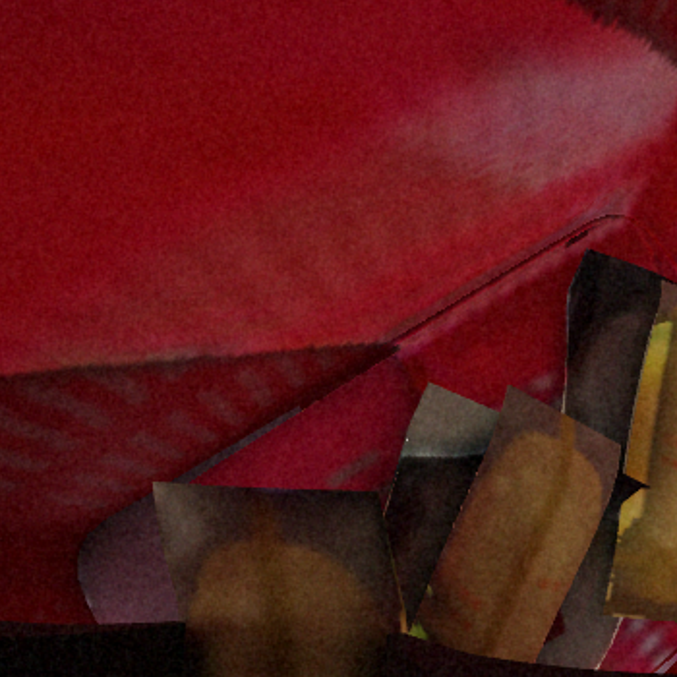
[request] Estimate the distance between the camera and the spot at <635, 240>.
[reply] Roughly 19.0 cm
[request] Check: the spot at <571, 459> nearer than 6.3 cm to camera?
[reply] No
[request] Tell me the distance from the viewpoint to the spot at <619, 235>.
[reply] Roughly 19.1 cm
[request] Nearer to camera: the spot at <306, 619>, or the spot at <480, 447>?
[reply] The spot at <306, 619>
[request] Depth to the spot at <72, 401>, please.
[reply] Roughly 10.1 cm
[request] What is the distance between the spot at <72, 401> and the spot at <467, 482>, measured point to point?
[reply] Roughly 10.7 cm
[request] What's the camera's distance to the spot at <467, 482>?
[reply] Roughly 14.1 cm
